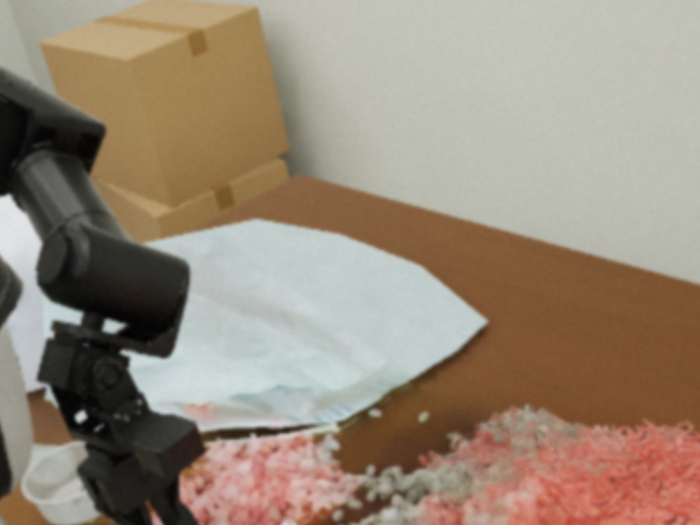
- distance from camera to the spot at (180, 446): 0.83 m
- farther from lens, the spot at (280, 261) or the spot at (153, 196): the spot at (153, 196)
- camera depth of the spot at (386, 144): 2.72 m
